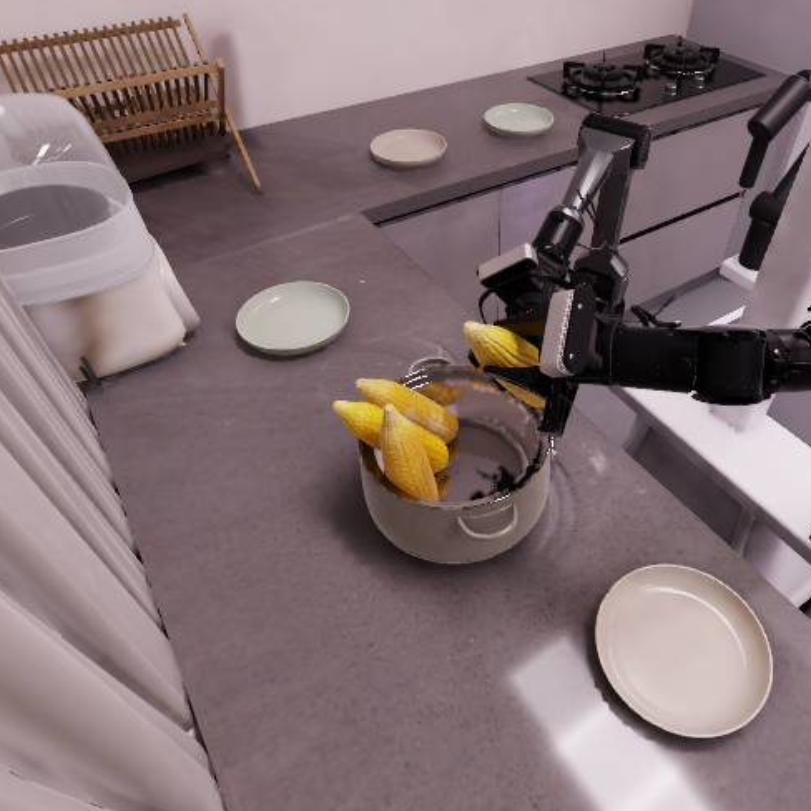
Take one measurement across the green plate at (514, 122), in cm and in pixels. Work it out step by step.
True span ≈ 19.5 cm
Edge pixels: (485, 120), (552, 120)
Span in pixels = 552 − 485 = 67 px
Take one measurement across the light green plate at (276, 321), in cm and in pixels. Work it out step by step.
True span ≈ 19.3 cm
Edge pixels: (236, 319), (346, 319)
Span in pixels = 346 − 236 = 110 px
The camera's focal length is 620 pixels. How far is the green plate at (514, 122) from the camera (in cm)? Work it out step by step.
Distance from the camera = focal length × true span ÷ span in pixels = 620 × 19.5 ÷ 67 = 180.4 cm
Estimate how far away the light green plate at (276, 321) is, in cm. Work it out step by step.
Distance from the camera = focal length × true span ÷ span in pixels = 620 × 19.3 ÷ 110 = 108.8 cm
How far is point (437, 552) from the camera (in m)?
0.752
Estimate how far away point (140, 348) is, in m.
1.005
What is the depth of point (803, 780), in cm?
63.4
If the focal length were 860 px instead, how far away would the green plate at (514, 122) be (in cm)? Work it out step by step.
Distance from the camera = focal length × true span ÷ span in pixels = 860 × 19.5 ÷ 67 = 250.3 cm
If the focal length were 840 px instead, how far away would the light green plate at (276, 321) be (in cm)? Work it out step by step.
Distance from the camera = focal length × true span ÷ span in pixels = 840 × 19.3 ÷ 110 = 147.4 cm
